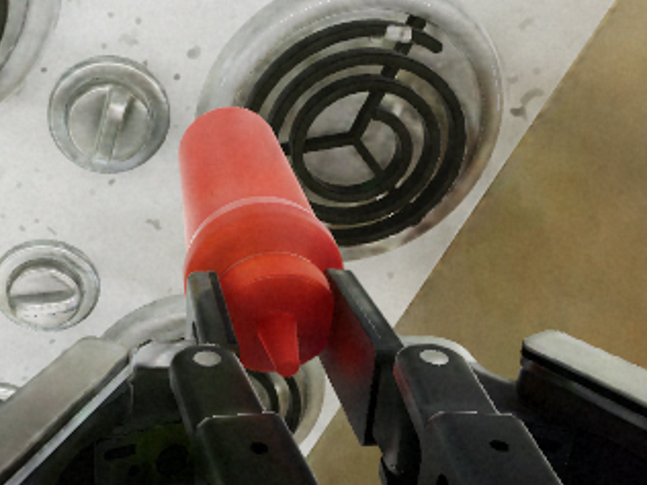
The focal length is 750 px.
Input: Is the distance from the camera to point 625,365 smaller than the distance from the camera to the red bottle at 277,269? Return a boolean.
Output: true
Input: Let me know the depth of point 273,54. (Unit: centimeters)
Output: 31.5cm
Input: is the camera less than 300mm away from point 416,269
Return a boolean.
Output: false
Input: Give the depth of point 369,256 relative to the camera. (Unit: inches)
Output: 14.8in
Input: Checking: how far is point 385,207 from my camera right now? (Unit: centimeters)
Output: 35.4cm
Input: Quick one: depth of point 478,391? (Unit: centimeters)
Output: 12.6cm
